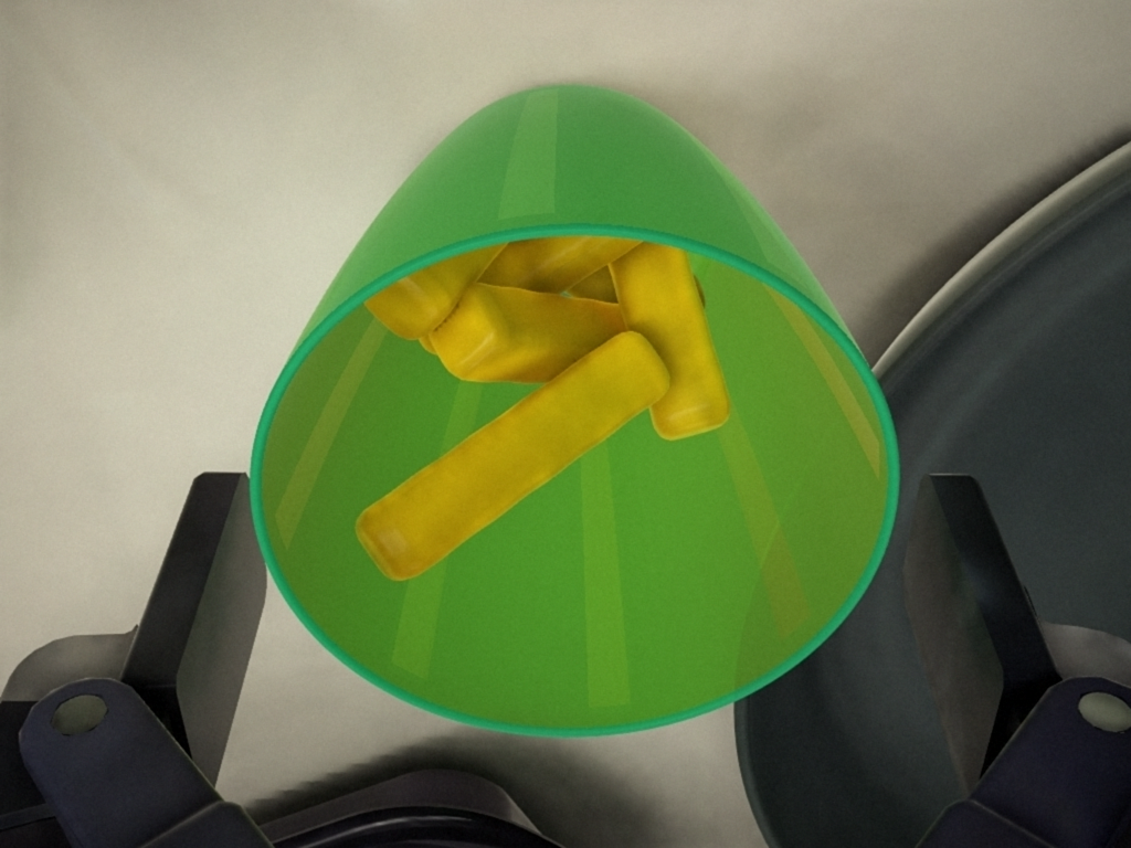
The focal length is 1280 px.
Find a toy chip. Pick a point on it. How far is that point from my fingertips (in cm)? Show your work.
Where the fingertips would meet: at (584, 470), depth ≈ 17.9 cm
Toy chip: at (593, 392), depth ≈ 18.1 cm
Ahead = object depth − fingertip depth = 18.1 − 17.9 = 0.2 cm
Right of the fingertips ≈ 0.1 cm
Down from the fingertips ≈ -1.1 cm
Straight-line distance = √(ahead² + right² + down²) = √(0.2² + 0.1² + (-1.1)²) = 1.1 cm
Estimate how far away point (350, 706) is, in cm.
28.8
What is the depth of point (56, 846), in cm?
12.4
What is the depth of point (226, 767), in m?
0.300
